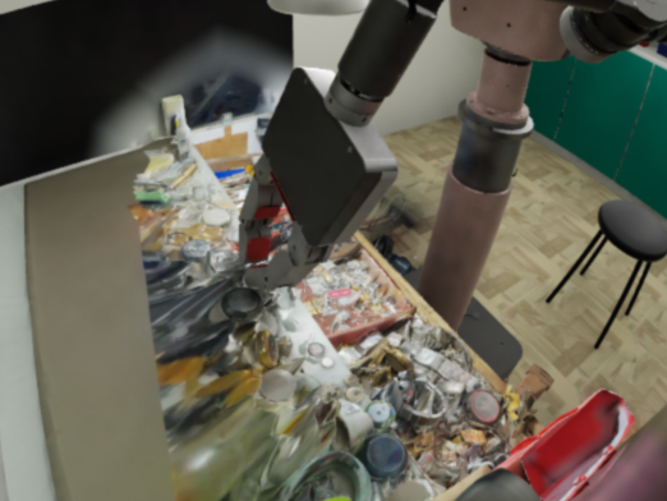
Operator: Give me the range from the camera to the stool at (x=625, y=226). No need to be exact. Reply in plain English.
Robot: The estimated depth of the stool at (x=625, y=226) from the camera is 58 inches.
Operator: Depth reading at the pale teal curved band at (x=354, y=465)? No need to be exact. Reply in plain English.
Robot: The pale teal curved band at (x=354, y=465) lies at roughly 15 inches from the camera.
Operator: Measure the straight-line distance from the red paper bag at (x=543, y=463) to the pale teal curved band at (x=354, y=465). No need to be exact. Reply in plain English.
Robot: Between the red paper bag at (x=543, y=463) and the pale teal curved band at (x=354, y=465), the distance is 11 inches.
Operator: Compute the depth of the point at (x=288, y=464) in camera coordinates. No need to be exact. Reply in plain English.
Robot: The point at (x=288, y=464) is at a depth of 16 inches.
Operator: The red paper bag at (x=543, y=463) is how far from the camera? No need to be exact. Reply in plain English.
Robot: The red paper bag at (x=543, y=463) lies at roughly 19 inches from the camera.
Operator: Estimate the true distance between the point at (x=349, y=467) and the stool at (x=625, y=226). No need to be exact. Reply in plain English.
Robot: The segment joining the point at (x=349, y=467) and the stool at (x=625, y=226) has a length of 61 inches.
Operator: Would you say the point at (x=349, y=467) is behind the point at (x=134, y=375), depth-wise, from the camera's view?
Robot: no
